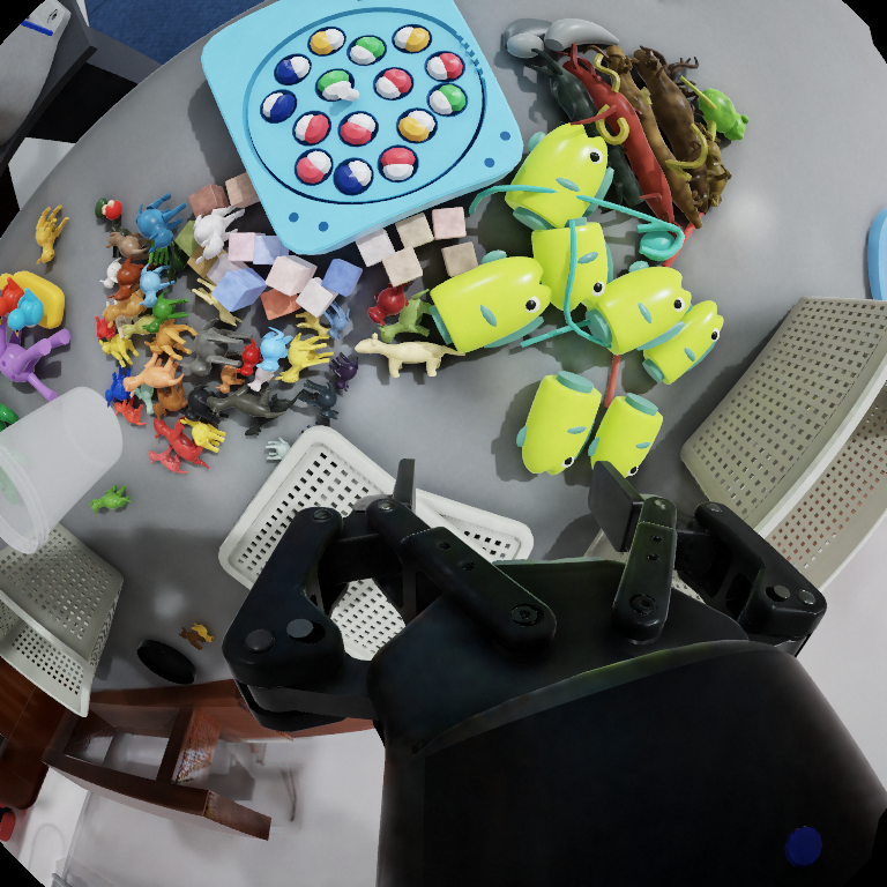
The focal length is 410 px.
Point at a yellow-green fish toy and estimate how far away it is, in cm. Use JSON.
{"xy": [556, 411], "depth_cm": 27.1}
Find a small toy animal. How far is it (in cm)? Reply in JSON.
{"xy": [277, 345], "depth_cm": 25.0}
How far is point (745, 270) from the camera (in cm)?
25.9
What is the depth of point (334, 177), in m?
0.202
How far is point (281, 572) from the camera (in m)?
0.086
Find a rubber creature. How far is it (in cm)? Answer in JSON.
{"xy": [684, 199], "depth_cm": 22.2}
